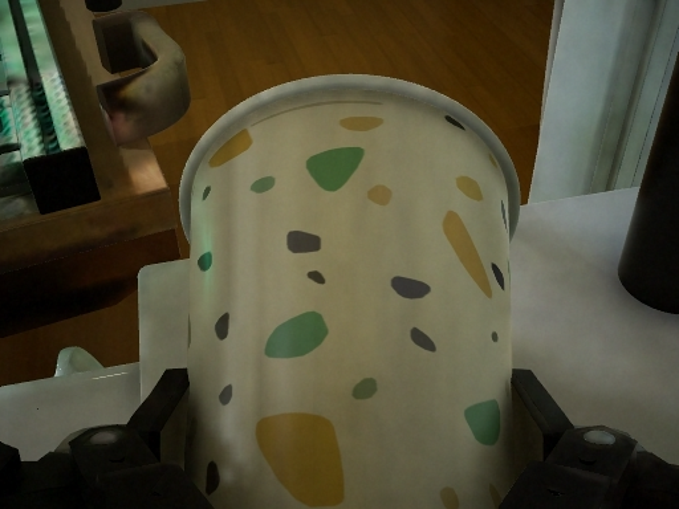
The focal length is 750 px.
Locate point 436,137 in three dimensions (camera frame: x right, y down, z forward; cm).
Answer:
(2.3, -2.8, 17.6)

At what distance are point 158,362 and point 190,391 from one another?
106 mm

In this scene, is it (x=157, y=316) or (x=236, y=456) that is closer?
(x=236, y=456)

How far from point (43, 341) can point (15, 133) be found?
3.930 ft

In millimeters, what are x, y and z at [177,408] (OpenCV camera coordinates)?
(-32, 30, 146)

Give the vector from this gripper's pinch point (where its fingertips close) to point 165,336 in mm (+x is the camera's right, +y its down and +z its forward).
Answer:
(-64, -6, 88)

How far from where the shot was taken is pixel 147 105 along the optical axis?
52.2cm

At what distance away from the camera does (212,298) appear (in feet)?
0.522

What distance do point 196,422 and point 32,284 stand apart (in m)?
0.397

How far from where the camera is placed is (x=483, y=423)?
13.8 cm

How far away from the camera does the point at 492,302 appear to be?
0.525 ft

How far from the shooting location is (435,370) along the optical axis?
137 mm

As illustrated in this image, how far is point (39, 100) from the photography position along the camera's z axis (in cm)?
50.9

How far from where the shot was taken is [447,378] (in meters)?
0.138

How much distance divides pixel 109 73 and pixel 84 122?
0.250 ft

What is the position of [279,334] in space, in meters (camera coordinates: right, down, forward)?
(-0.011, 0.015, 0.141)

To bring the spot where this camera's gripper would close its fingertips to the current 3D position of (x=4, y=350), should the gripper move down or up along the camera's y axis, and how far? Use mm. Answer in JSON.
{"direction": "down", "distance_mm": 164}

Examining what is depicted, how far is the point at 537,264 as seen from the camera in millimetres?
289

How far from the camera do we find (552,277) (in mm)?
283

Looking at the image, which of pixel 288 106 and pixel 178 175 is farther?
pixel 178 175

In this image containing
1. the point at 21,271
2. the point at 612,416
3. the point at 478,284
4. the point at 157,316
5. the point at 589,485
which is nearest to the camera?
the point at 589,485

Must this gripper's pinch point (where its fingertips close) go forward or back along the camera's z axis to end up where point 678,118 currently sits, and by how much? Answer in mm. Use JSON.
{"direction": "forward", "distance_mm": 50}

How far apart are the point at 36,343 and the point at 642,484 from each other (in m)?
1.600

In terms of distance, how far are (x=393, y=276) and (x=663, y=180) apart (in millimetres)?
136

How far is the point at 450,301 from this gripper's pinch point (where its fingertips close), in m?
0.043

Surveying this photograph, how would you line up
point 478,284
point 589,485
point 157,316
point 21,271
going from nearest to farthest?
point 589,485, point 478,284, point 157,316, point 21,271
